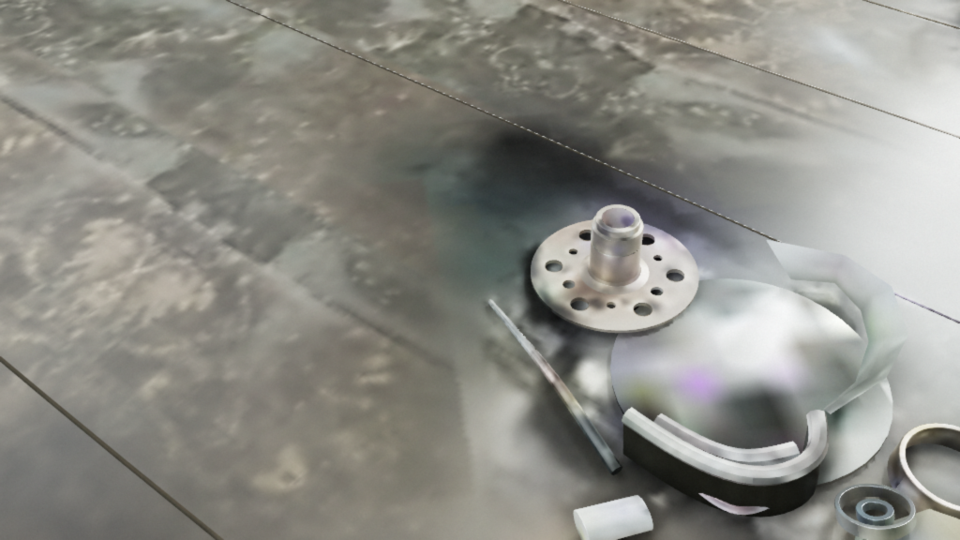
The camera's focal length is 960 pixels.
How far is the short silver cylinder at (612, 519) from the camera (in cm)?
45.4
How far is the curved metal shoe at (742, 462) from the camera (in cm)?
45.4
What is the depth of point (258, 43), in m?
0.79
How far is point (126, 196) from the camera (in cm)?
64.7
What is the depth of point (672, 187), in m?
0.65
